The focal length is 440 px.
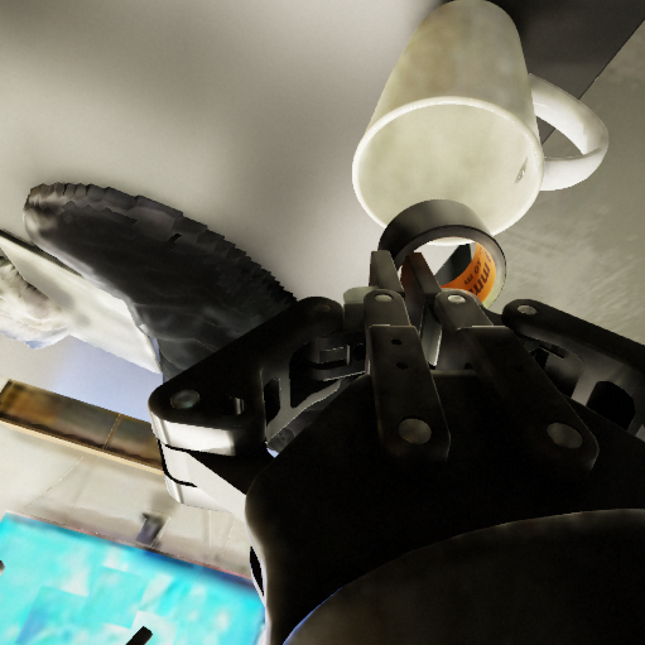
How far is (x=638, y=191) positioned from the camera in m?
1.074

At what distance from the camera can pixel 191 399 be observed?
86mm

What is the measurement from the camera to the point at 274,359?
102 mm

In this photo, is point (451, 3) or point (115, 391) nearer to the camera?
point (451, 3)

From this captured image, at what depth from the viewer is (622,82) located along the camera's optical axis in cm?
88.1

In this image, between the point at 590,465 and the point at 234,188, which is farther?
the point at 234,188

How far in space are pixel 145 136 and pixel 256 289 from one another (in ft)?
0.615

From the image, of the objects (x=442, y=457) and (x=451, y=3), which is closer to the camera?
(x=442, y=457)

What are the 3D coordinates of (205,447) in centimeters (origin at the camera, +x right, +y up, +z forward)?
(-2.3, -2.4, 8.4)

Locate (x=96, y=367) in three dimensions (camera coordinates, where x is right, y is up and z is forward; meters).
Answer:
(-0.513, -0.103, 0.994)

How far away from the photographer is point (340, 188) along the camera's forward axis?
1.180 ft

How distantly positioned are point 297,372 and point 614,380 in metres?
0.082

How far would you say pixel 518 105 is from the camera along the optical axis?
17.0 centimetres

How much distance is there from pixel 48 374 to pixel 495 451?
1.326m

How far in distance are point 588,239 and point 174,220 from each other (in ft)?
3.969

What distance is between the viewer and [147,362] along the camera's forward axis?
2.750 ft

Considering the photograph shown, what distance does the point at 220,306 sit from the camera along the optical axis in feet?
1.672
